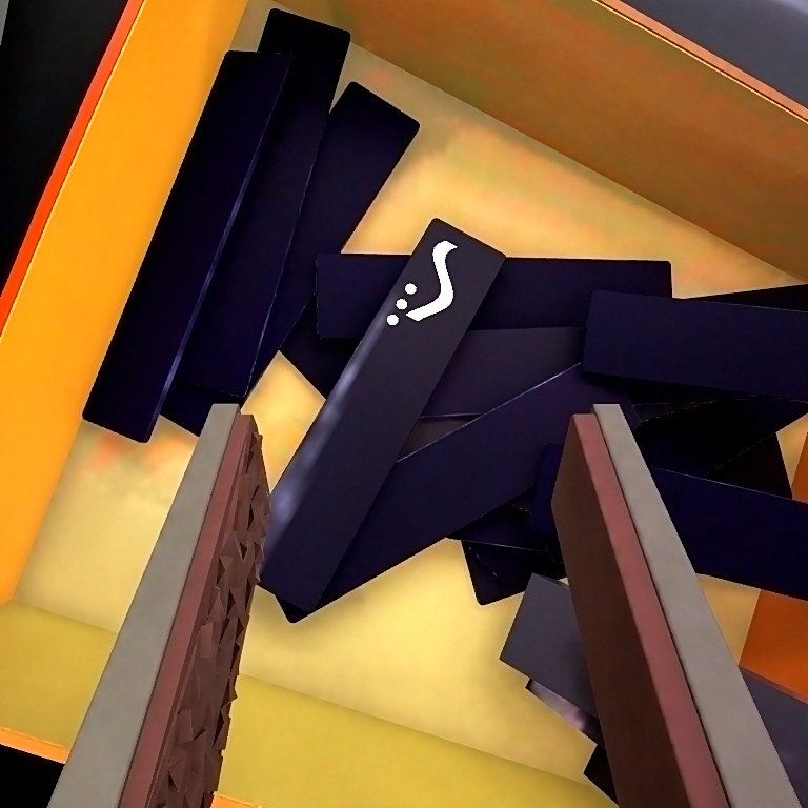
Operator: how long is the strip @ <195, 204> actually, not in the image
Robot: 106 mm
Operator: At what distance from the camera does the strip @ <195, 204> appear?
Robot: 164 mm
